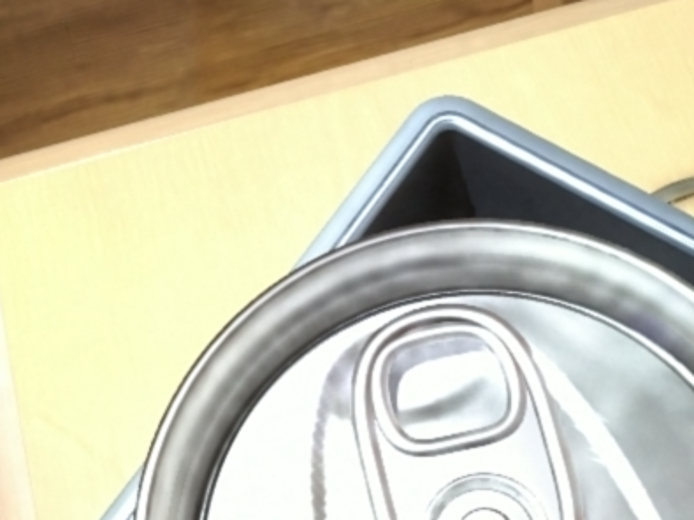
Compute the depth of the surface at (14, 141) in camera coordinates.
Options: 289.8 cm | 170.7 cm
170.7 cm
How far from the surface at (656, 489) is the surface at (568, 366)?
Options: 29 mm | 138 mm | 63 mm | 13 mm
13 mm
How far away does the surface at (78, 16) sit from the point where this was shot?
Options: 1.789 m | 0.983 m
1.789 m
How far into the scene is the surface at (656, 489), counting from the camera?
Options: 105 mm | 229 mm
105 mm
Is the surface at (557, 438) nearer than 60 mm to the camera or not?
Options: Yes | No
No
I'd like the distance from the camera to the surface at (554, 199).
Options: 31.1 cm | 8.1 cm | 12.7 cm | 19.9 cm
31.1 cm
